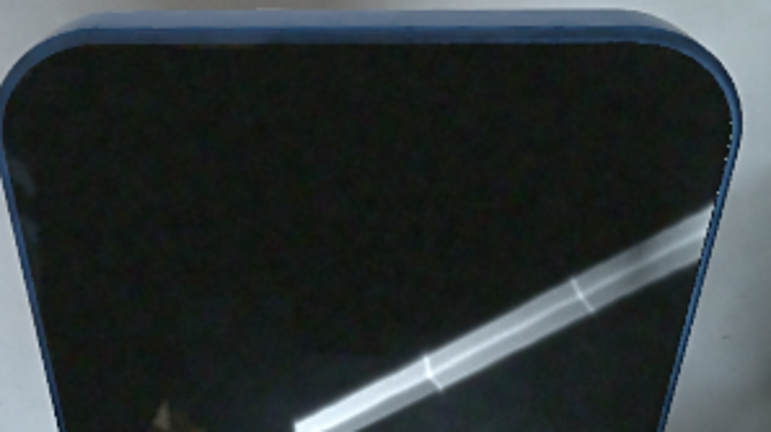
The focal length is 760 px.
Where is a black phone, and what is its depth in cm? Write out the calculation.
Pixel: (381, 376)
Endpoints: (36, 331), (690, 331)
Size in the image = 690 - 36 = 654 px
Actual size ≈ 7.0 cm
Distance = focal length * actual size / size in the image = 760 * 7.0 / 654 = 8.1 cm
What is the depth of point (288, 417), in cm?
8.7
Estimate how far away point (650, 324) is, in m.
0.08
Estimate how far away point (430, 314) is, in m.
0.08
